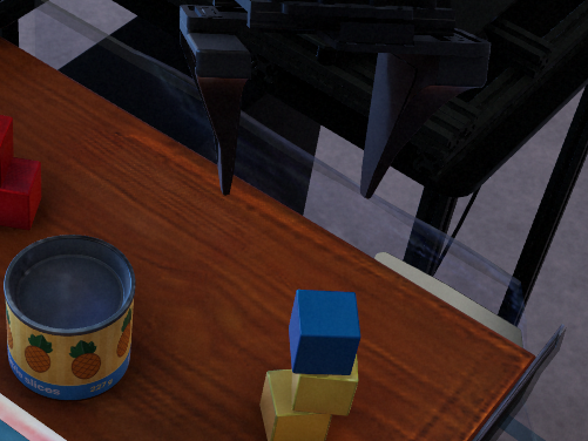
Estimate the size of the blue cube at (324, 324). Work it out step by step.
Physical size ≈ 4.0 cm
Endpoints: (323, 373), (326, 291)
Apparent size = √((326 - 323)² + (373 - 291)²) = 82 px
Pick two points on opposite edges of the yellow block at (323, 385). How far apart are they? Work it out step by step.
Physical size ≈ 3.3 cm
Endpoints: (292, 385), (356, 385)
Apparent size = 356 - 292 = 64 px
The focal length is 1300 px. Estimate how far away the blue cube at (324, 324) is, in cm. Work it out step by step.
Distance from the camera = focal length × physical size / apparent size = 1300 × 4.0 / 82 = 63.4 cm
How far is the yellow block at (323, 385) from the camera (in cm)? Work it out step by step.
Distance from the camera = focal length × physical size / apparent size = 1300 × 3.3 / 64 = 67.0 cm
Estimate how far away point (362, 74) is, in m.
0.864
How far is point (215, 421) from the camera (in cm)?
67.2
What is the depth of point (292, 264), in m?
0.753
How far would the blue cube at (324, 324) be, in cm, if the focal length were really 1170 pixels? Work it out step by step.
Distance from the camera = focal length × physical size / apparent size = 1170 × 4.0 / 82 = 57.1 cm
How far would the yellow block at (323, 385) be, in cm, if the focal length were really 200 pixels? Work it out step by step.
Distance from the camera = focal length × physical size / apparent size = 200 × 3.3 / 64 = 10.3 cm
